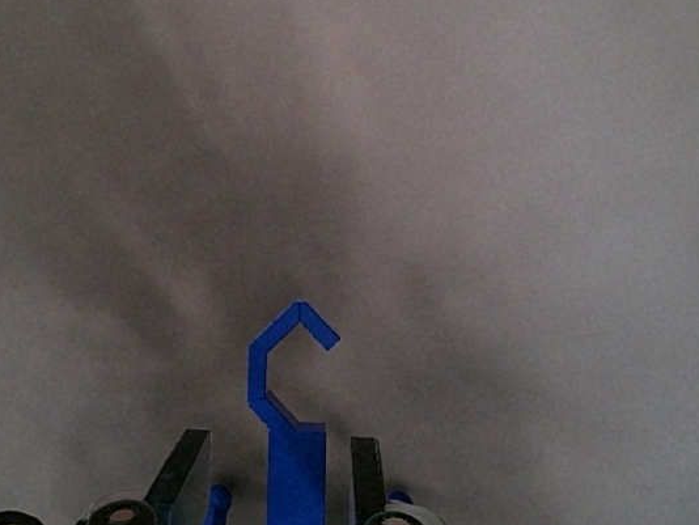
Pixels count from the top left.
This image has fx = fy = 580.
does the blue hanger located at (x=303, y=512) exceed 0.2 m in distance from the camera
Nope.

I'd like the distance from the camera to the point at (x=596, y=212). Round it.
17 cm.

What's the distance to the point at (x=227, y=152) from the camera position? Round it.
15 cm.

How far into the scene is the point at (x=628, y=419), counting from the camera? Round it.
21 cm.

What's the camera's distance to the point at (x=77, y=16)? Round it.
13 cm.

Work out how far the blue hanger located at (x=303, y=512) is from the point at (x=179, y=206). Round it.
9 cm.

